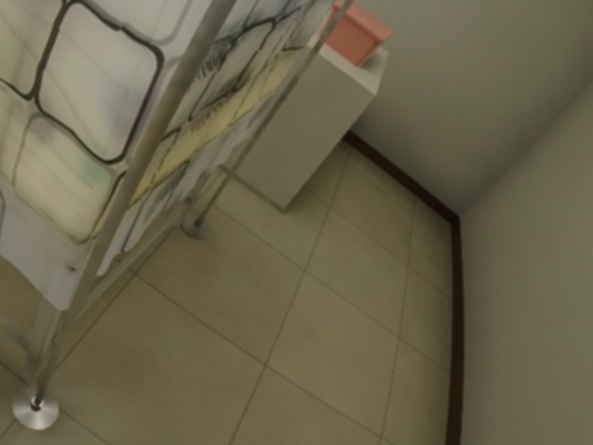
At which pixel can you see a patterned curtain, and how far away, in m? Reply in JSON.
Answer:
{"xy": [24, 4], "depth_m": 0.551}

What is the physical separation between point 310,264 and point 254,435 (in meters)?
0.953

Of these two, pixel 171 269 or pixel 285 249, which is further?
pixel 285 249

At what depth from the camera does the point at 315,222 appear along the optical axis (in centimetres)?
251.7

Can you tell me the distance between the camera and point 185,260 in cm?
183.3

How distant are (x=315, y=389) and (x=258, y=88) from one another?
1.171m

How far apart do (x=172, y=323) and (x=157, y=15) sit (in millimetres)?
1291

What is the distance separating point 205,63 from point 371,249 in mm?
2119

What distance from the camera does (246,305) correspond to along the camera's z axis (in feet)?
6.128

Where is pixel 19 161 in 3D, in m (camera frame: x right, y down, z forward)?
(-0.466, -0.102, 0.690)

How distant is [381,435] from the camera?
1.811m

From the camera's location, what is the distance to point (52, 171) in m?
0.674

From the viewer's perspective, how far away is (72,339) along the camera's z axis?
1338mm

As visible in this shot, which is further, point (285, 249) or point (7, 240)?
point (285, 249)

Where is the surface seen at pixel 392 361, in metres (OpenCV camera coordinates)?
(0.464, 0.660, 2.144)

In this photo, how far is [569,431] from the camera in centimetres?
141.5

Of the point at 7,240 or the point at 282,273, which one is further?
the point at 282,273

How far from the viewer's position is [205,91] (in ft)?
2.501
